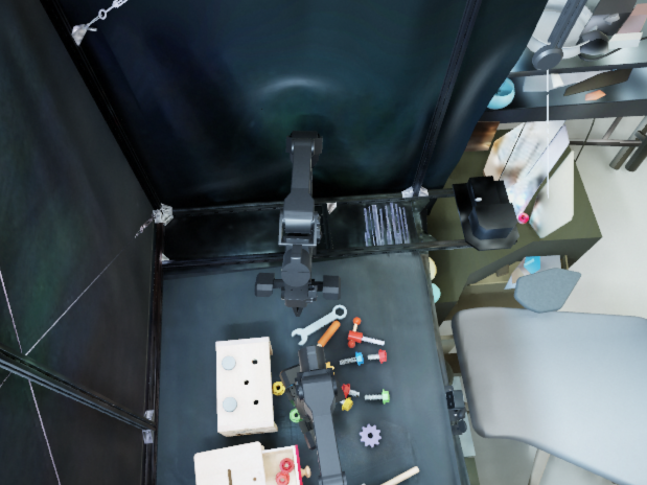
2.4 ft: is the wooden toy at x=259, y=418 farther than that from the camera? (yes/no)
yes
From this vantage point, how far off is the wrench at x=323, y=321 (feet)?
The camera sees the wrench at x=323, y=321 at a depth of 4.7 ft.
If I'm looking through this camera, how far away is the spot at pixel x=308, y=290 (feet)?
In camera coordinates, the spot at pixel x=308, y=290 has a depth of 3.6 ft.
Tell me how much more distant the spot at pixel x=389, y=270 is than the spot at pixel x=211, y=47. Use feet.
From the camera, the spot at pixel x=389, y=270 is more distant than the spot at pixel x=211, y=47 by 1.5 ft.
